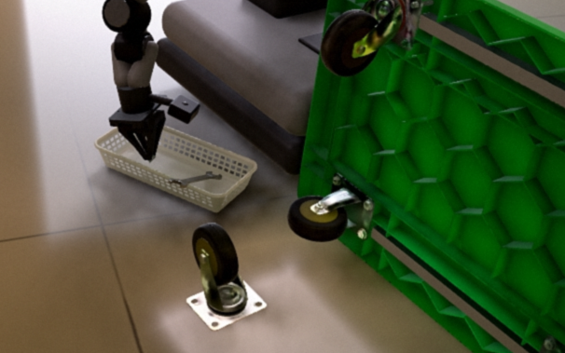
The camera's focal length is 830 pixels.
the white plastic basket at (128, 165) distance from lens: 145 cm.
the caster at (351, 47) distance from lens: 111 cm.
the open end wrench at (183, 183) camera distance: 135 cm.
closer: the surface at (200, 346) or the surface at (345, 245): The surface at (200, 346).
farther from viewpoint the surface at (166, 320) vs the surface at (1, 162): The surface at (1, 162).
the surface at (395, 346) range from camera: 119 cm.
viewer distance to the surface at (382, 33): 112 cm.
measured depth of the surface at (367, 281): 130 cm.
